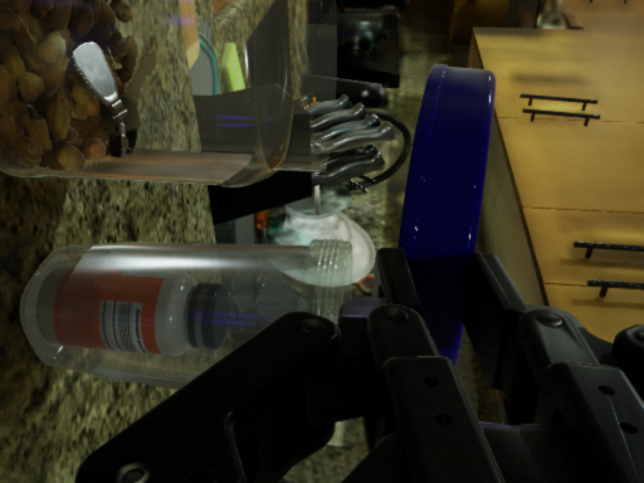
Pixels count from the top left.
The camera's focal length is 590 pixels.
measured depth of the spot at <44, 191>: 36 centimeters
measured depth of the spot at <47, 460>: 38 centimeters
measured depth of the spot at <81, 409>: 42 centimeters
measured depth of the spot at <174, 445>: 9 centimeters
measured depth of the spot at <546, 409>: 11 centimeters
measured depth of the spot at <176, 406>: 9 centimeters
